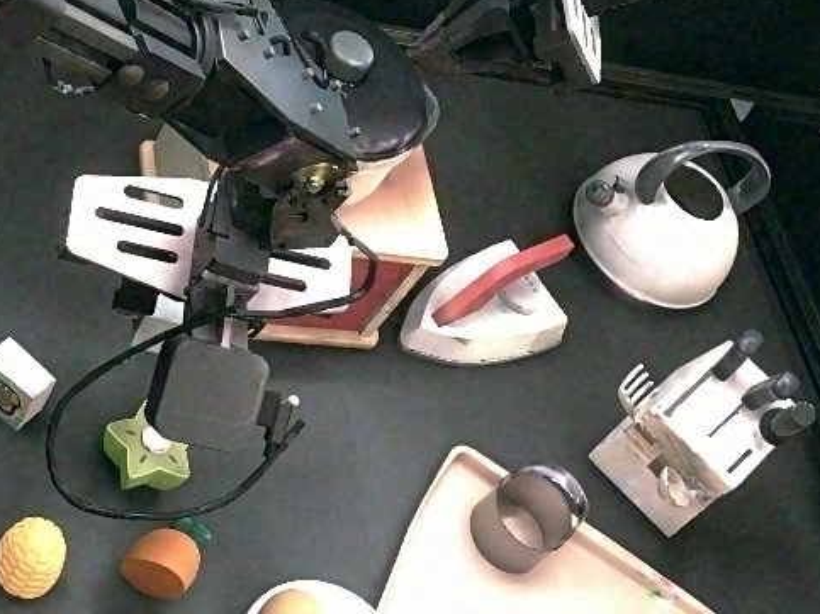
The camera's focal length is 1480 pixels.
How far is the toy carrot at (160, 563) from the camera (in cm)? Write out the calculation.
Actual span ≈ 4.5 cm
Edge pixels: (143, 591), (190, 520)
Apparent span = √((190 - 143)² + (591 - 520)²) = 85 px
Depth = focal length × actual span / apparent span = 1480 × 4.5 / 85 = 78.4 cm
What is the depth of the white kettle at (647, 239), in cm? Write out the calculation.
Actual span ≈ 13.3 cm
Edge pixels: (619, 298), (696, 140)
Apparent span = √((696 - 619)² + (298 - 140)²) = 176 px
Depth = focal length × actual span / apparent span = 1480 × 13.3 / 176 = 111.8 cm
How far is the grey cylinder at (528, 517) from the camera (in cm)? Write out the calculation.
Actual span ≈ 5.4 cm
Edge pixels: (497, 483), (558, 549)
Apparent span = √((558 - 497)² + (549 - 483)²) = 90 px
Depth = focal length × actual span / apparent span = 1480 × 5.4 / 90 = 88.8 cm
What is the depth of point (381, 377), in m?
0.968
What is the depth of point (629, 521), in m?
0.986
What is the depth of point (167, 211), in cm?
73.6
